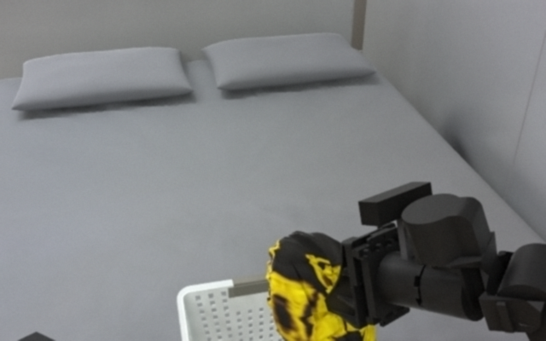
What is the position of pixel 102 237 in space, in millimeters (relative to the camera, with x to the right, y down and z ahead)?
(-418, 164, 1477)

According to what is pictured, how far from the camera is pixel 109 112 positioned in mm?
2052

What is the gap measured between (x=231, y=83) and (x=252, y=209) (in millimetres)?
685

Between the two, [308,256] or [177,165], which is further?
[177,165]

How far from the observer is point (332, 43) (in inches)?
92.09

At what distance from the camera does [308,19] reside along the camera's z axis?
8.224ft

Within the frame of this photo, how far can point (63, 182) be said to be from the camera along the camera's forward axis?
168.2 cm

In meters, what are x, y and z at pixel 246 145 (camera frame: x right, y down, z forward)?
(-0.083, -0.078, 1.862)

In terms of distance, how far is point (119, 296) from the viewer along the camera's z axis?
4.284 feet

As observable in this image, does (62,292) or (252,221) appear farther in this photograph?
(252,221)

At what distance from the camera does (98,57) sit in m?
2.19

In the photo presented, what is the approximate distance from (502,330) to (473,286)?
47 millimetres

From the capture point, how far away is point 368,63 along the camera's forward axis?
2236 mm

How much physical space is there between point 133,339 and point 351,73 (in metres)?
1.36

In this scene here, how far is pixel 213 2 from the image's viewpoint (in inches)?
93.49

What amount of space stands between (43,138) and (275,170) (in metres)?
0.75

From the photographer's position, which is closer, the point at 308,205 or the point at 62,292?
the point at 62,292
